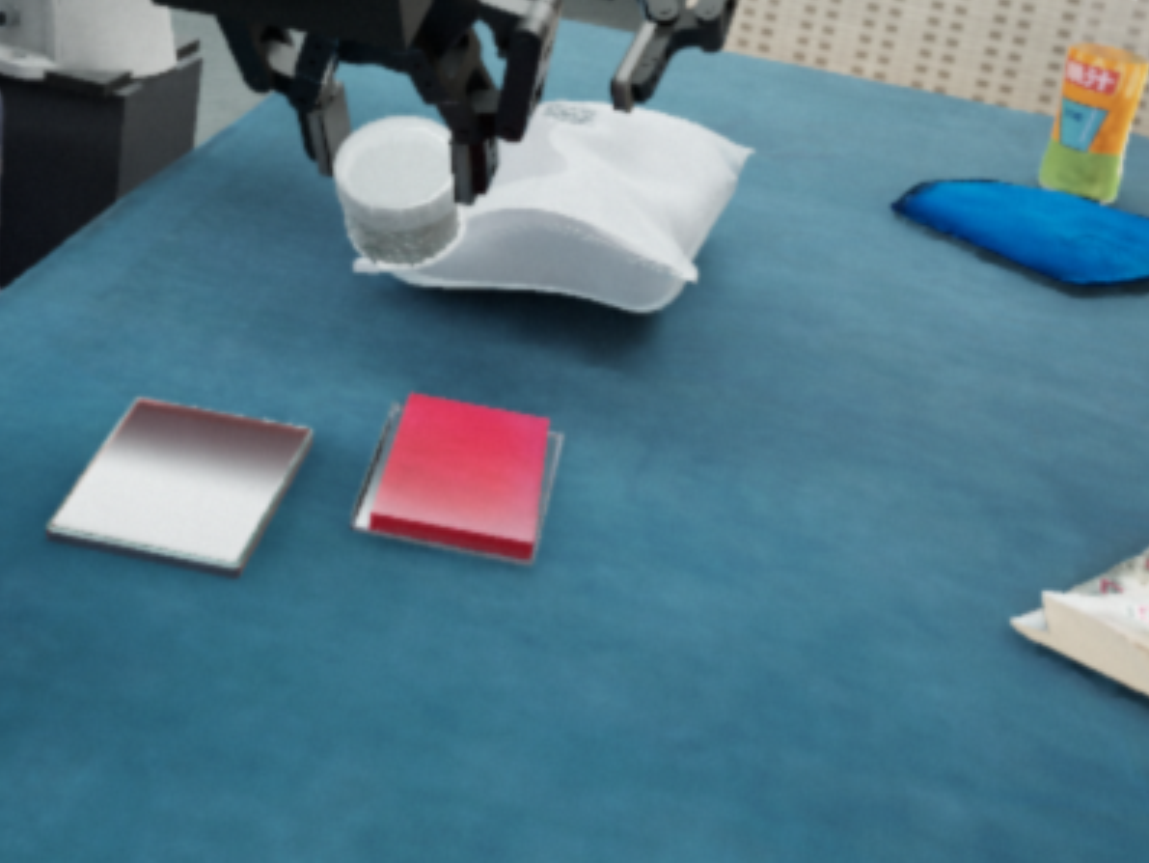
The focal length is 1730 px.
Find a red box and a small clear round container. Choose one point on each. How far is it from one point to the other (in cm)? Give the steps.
Red box: at (507, 461), depth ≈ 74.9 cm
Small clear round container: at (409, 247), depth ≈ 71.1 cm
Offset in the image plane ≈ 10.0 cm
Depth offset = 74.9 - 71.1 = 3.8 cm
Total distance = sqrt(offset in the image plane^2 + depth offset^2) = sqrt(10.0^2 + 3.8^2) = 10.7 cm
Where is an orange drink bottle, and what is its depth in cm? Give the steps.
Position in the image: (1089, 152)
Edge pixels: (1065, 64), (1143, 84)
Span in pixels = sqrt((1143 - 1065)^2 + (84 - 64)^2) = 81 px
Real span ≈ 5.7 cm
Distance from the camera = focal length * real span / span in pixels = 1730 * 5.7 / 81 = 121.7 cm
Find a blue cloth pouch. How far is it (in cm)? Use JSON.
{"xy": [1020, 224], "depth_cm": 118.3}
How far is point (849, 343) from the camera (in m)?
0.974
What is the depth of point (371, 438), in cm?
77.2
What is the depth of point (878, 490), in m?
0.802
